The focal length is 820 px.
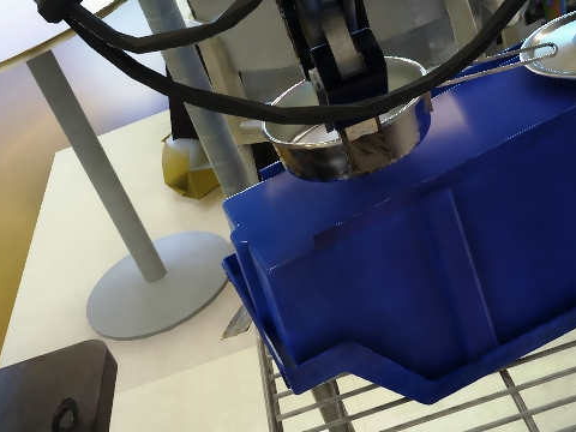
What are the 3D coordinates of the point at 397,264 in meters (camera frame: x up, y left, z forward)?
(-0.027, -0.062, 0.465)

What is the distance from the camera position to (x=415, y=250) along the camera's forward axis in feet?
1.525

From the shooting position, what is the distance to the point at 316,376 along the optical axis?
45.8 cm

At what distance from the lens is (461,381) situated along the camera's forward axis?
1.632 ft

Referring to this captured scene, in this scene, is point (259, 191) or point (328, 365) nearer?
point (328, 365)

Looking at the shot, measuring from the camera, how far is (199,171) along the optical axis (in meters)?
2.302

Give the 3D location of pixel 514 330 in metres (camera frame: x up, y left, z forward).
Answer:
(-0.070, -0.139, 0.508)

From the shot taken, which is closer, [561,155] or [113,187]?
[561,155]

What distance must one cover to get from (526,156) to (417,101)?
78 mm

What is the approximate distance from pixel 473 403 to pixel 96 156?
1.452m

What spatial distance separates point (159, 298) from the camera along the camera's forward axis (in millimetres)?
1952

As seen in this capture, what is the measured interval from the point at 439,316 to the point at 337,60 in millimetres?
209

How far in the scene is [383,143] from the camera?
41.9 cm

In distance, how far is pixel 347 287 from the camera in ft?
1.509

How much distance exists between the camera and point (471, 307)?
1.586 feet

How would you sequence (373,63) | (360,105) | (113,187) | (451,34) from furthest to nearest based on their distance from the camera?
(113,187) → (451,34) → (373,63) → (360,105)

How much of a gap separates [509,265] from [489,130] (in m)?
0.081

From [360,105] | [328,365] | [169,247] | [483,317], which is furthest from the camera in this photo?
[169,247]

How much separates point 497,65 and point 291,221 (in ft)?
0.610

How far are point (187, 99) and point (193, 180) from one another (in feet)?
6.653

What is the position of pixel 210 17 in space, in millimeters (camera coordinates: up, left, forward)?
(367, 143, 1506)

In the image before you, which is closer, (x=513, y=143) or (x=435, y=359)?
(x=513, y=143)

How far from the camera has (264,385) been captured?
556 mm
